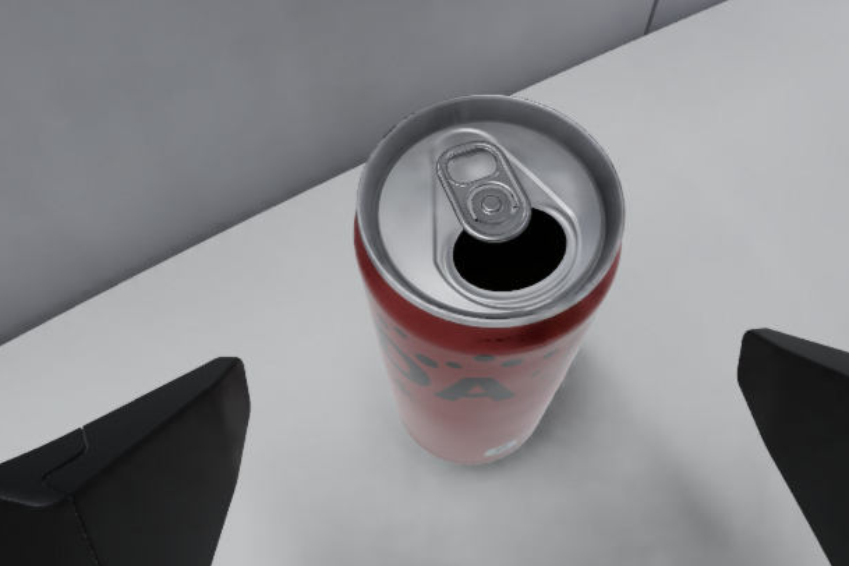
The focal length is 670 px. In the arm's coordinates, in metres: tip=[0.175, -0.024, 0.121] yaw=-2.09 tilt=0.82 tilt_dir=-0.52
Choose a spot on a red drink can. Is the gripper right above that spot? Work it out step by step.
Red drink can: at (473, 176)
Spot straight below the gripper: (470, 492)
Gap right in the image ≈ -0.002 m
Gap up in the image ≈ 0.046 m
Image right, in the arm's axes = (cos(yaw), sin(yaw)) = (cos(-2.09), sin(-2.09)) = (-0.496, -0.868)
Image up, in the arm's axes = (-sin(yaw), cos(yaw)) = (0.868, -0.496)
Move = gap right · image right + gap up · image up = -0.002 · (-0.496, -0.868) + 0.046 · (0.868, -0.496) = (0.041, -0.021) m
Goal = tip + move = (0.175, -0.024) + (0.041, -0.021) = (0.216, -0.045) m
Length of the move = √(0.041² + (-0.021)²) = 0.046 m
Lined up (within 0.02 m)? 0.046 ≥ 0.02, so no
